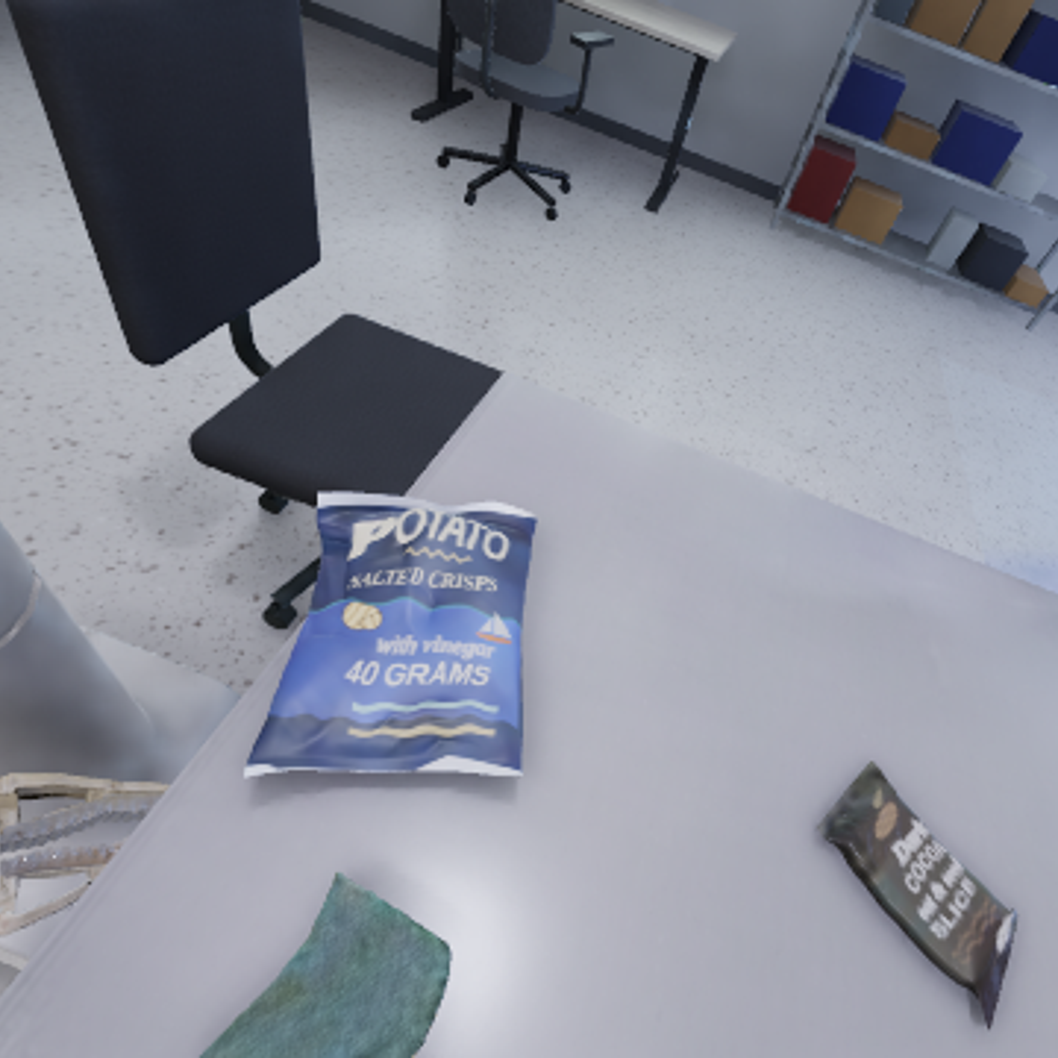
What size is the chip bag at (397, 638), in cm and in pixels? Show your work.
True size ≈ 12.7 cm
Endpoints: (300, 633), (522, 646)
Size in pixels = sqrt((522 - 300)^2 + (646 - 633)^2) = 222 px
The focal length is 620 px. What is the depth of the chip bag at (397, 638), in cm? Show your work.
Depth = focal length * true size / size in pixels = 620 * 12.7 / 222 = 35.5 cm
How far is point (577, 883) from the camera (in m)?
0.339
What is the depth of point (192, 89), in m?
0.772
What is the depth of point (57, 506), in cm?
132.4
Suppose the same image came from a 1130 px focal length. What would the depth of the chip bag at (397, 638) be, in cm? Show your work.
Depth = focal length * true size / size in pixels = 1130 * 12.7 / 222 = 64.6 cm
